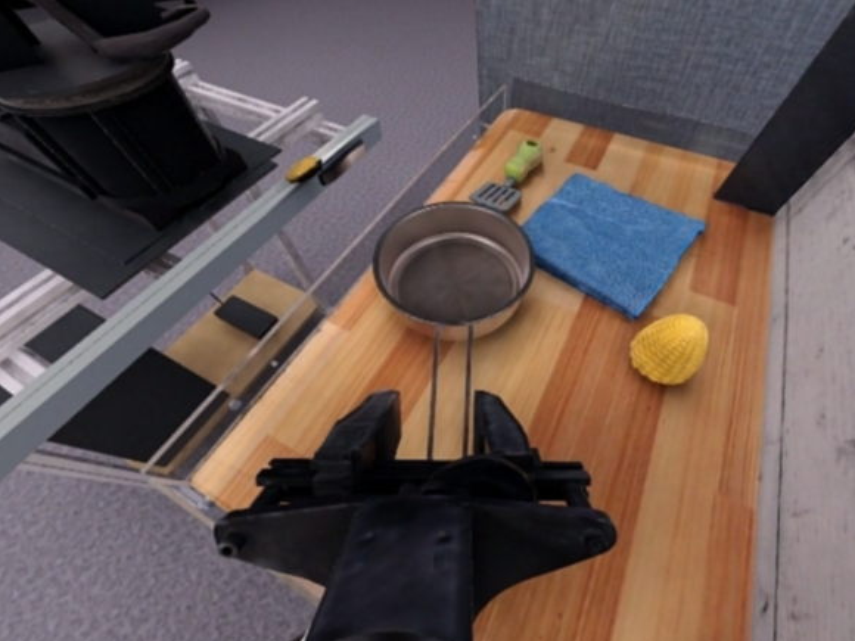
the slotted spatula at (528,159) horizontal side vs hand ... right
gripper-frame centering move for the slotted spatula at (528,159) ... right: 0.062 m; up: 0.136 m
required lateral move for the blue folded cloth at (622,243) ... right
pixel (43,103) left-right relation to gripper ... left
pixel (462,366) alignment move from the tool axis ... right: 0.009 m; up: 0.001 m
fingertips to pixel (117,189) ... left: 0.227 m; up: 0.106 m; forward: 0.113 m
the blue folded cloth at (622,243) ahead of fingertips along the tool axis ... 0.112 m
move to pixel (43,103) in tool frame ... left: 0.215 m; up: 0.144 m; forward: 0.069 m
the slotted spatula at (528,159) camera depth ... 0.282 m
